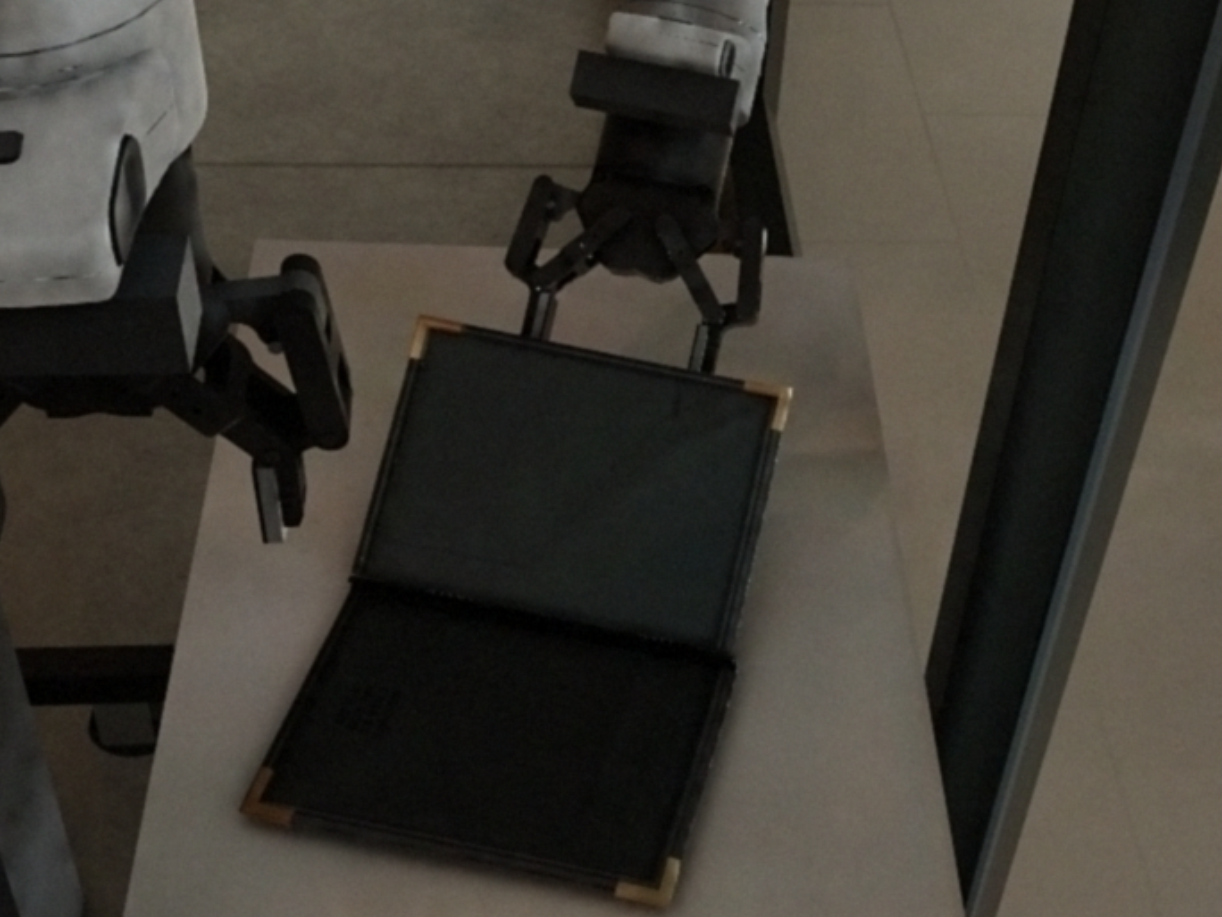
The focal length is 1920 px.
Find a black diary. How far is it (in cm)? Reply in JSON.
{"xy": [565, 669], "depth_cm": 101.7}
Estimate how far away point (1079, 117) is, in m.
0.962
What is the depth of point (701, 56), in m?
1.029
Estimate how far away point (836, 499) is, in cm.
113.5
